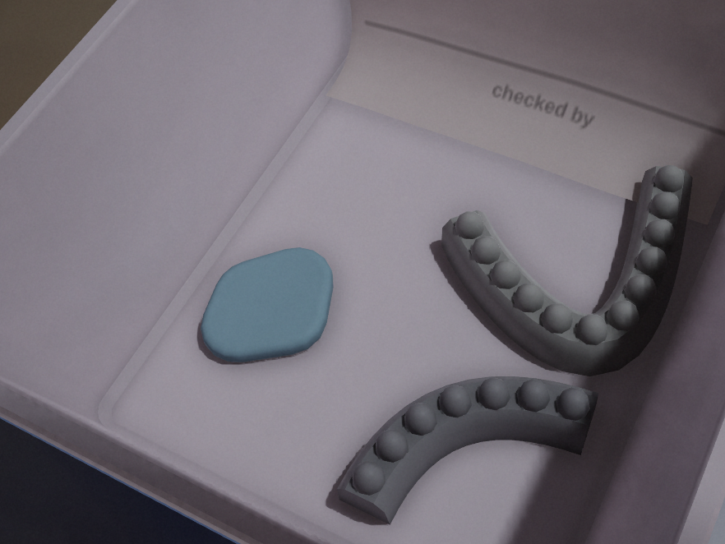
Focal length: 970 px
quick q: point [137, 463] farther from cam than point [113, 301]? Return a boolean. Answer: false
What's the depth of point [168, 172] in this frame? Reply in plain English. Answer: I'd say 24 cm.
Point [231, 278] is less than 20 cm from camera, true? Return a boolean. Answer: false
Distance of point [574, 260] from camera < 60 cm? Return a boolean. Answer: true
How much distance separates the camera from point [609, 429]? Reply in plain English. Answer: It's about 22 cm away.
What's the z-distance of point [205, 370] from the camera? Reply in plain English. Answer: 24 cm, roughly.
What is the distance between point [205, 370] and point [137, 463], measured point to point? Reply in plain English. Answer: Looks like 9 cm.
